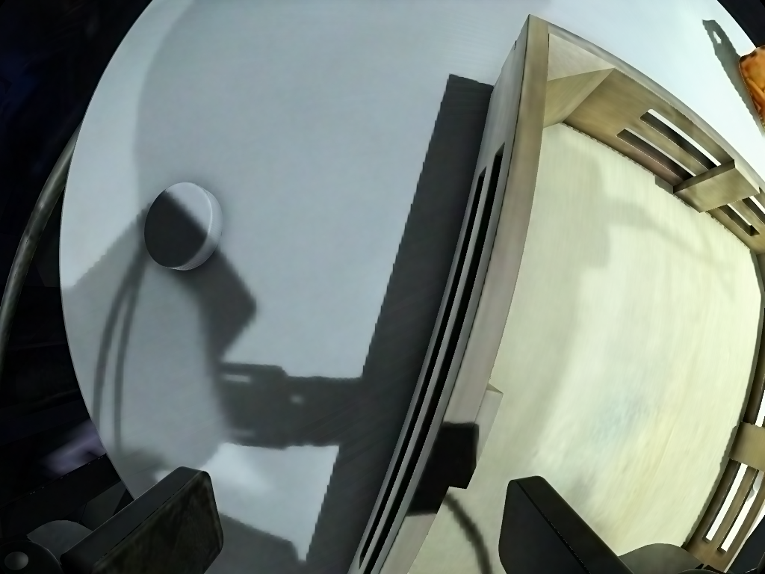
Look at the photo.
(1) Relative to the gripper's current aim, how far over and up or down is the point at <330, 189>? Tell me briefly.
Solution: Approximately 1.7 cm left and 9.6 cm up.
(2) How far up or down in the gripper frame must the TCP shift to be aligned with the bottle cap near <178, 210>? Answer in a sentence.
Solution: That's 8.8 cm up, gripper frame.
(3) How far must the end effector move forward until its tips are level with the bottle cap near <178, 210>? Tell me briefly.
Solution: 6.2 cm ahead.
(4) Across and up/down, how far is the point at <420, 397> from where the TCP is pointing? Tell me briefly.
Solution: 2.0 cm right and 1.1 cm up, roughly.
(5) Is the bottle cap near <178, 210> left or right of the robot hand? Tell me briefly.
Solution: Left.
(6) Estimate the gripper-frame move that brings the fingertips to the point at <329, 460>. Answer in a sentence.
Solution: Move the gripper 1.9 cm left, 2.4 cm down and 7.4 cm forward.
